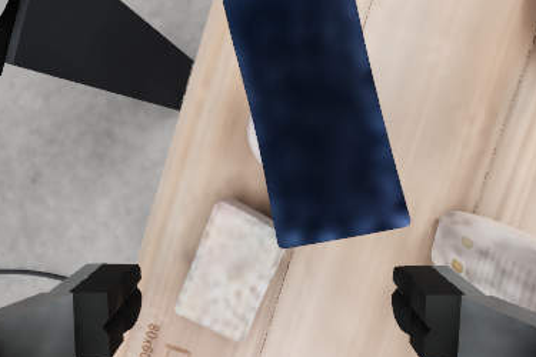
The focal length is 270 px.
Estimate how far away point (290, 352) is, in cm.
27.5
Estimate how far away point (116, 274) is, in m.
0.074
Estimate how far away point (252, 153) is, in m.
0.275
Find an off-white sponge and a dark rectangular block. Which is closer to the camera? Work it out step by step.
Off-white sponge: at (229, 284), depth ≈ 25.3 cm
Dark rectangular block: at (306, 104), depth ≈ 12.8 cm
Depths: 12.8 < 25.3
Answer: dark rectangular block
